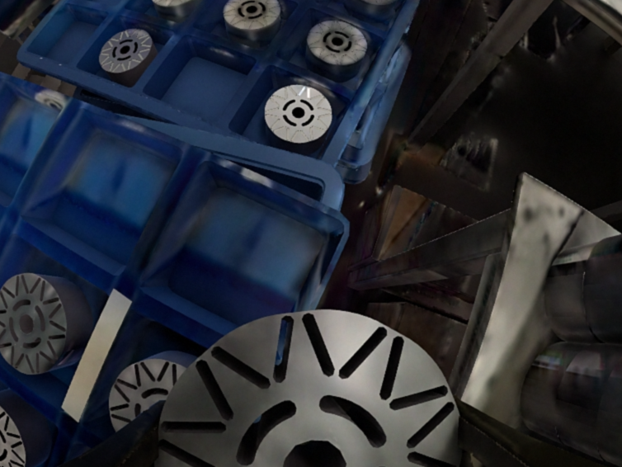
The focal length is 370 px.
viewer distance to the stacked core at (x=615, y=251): 176 millimeters
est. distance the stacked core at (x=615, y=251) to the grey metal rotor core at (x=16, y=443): 446 millimeters
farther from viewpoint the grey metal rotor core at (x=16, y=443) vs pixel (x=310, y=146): Pixel (x=310, y=146)
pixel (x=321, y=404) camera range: 85 millimeters
